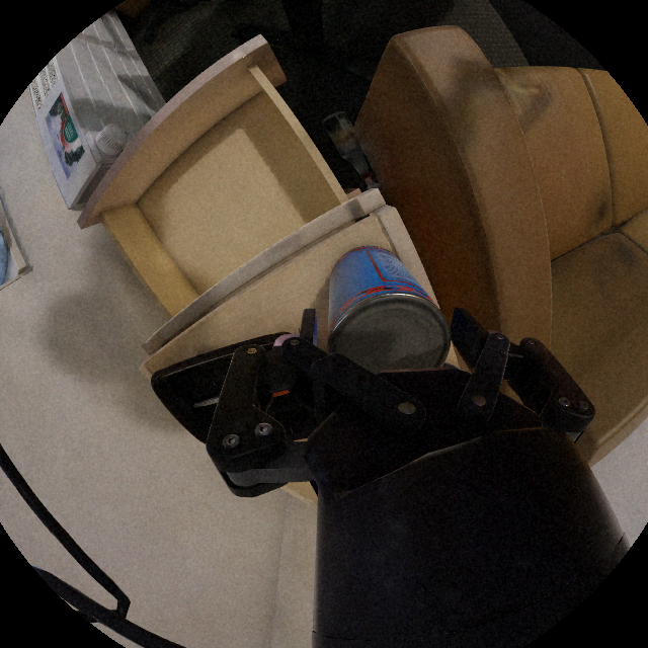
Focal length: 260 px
you're the gripper. is the point at (370, 239) less than 7 centimetres from your fingertips?
no
Q: how far are the fingertips from the point at (429, 206)? Answer in a sentence.
Measured from the fingertips, the point at (429, 206) is 32.8 centimetres away.
Which way should I jog the tool to line it up with the point at (207, 136), left or right? Answer in a sentence.
Horizontally, the point at (207, 136) is offset from the gripper to the left.
To aim straight at the point at (207, 136), how far up or down in the gripper's own frame should the gripper travel? Answer in a sentence.
The TCP, moving up or down in the tool frame to center on the point at (207, 136), needs to go 19.2 centimetres up.
